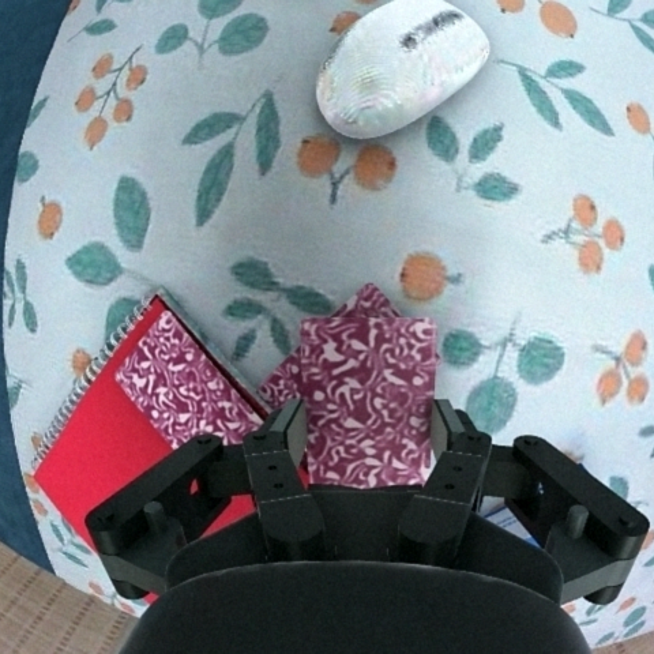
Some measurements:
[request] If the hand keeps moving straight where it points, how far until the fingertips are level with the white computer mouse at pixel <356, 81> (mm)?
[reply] approximately 10 mm
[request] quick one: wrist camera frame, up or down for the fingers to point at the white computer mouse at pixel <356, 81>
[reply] up
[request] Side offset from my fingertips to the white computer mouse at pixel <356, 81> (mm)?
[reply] left 6 mm
